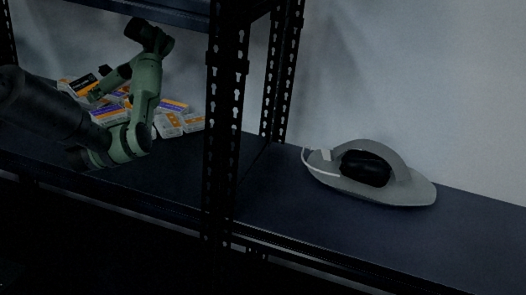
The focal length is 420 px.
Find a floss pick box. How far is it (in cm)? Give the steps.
Position in the image: (169, 126)
Opposite edges: (156, 127), (181, 123)
Size in pixels = √((181 − 156)² + (127 − 123)²) = 25 px
Physical size ≈ 6.9 cm
Depth = focal length × physical size / size in pixels = 420 × 6.9 / 25 = 115.9 cm
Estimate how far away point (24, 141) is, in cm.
103.5
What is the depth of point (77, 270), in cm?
127.4
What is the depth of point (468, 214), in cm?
104.0
